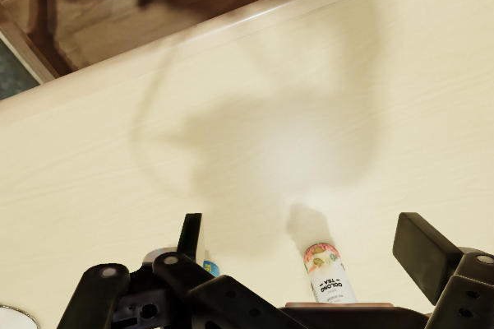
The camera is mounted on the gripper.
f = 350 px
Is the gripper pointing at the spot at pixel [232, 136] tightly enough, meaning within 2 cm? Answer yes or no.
no
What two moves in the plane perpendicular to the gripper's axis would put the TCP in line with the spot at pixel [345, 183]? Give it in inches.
6.2 in to the right, then 4.6 in down
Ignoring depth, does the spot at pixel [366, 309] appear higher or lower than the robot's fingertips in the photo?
lower
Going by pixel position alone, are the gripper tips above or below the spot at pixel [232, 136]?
below
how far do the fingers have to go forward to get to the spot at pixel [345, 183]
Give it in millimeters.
approximately 388 mm
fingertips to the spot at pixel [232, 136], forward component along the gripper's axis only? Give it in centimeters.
approximately 35.0 cm
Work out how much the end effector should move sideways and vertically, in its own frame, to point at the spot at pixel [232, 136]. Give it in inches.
1.1 in to the left, then 1.3 in down
